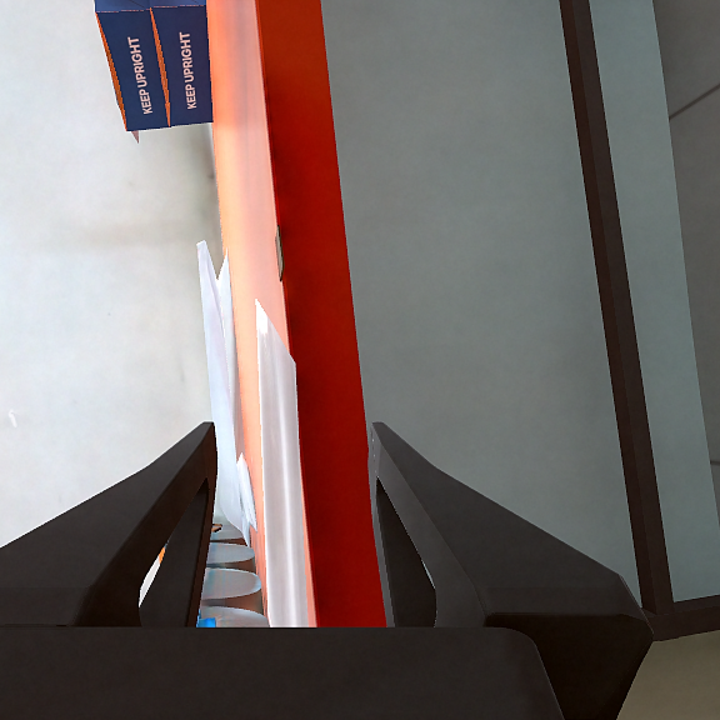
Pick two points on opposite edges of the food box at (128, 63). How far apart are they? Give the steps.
Actual span ≈ 5.7 cm
Endpoints: (110, 67), (158, 59)
Span in the image = √((158 - 110)² + (67 - 59)²) = 49 px
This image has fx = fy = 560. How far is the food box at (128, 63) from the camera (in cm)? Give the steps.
Distance from the camera = focal length × actual span / span in the image = 560 × 5.7 / 49 = 65.1 cm
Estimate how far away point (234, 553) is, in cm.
64.7
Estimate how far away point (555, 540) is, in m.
0.08
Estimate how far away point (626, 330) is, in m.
0.86
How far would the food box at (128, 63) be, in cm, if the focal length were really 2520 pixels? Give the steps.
Distance from the camera = focal length × actual span / span in the image = 2520 × 5.7 / 49 = 293.1 cm
